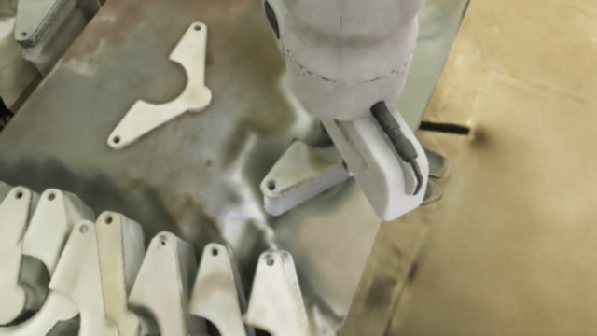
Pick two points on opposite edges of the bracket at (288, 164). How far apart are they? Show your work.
Physical span ~ 7.3 cm
Edges: (264, 178), (329, 144)
Apparent span = sqrt((329 - 264)**2 + (178 - 144)**2) = 73 px
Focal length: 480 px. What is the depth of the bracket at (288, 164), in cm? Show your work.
Distance = focal length * physical span / apparent span = 480 * 7.3 / 73 = 48.0 cm
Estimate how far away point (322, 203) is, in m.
0.523
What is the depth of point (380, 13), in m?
0.242
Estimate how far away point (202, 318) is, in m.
0.470
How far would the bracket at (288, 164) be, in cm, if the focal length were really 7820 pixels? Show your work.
Distance = focal length * physical span / apparent span = 7820 * 7.3 / 73 = 782.0 cm
